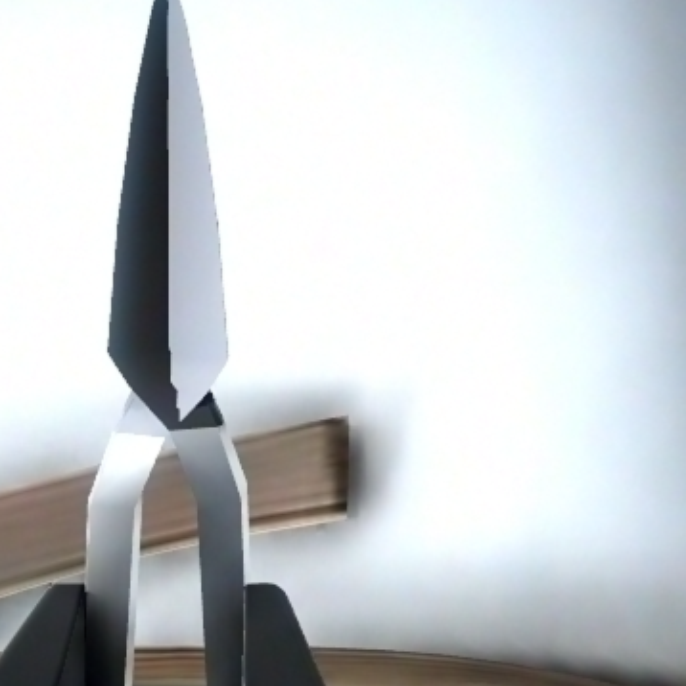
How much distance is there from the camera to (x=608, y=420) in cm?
24.6

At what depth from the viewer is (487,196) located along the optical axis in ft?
0.794

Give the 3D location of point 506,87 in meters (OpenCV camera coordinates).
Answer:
(0.025, -0.040, 0.241)

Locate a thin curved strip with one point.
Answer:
(416,681)

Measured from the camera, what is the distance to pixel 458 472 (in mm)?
246

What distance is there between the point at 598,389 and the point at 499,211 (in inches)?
1.30

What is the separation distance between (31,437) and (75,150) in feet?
0.153

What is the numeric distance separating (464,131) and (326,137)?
22 millimetres

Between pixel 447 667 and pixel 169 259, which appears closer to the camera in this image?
pixel 169 259

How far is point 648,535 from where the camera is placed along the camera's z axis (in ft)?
0.814

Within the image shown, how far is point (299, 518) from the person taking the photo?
0.789ft

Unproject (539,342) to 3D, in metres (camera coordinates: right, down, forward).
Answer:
(0.031, 0.000, 0.244)

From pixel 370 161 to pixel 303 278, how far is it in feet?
0.069

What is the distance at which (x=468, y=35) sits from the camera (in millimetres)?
240

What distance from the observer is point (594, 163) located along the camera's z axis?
0.795 ft

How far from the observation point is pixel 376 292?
24.3 centimetres
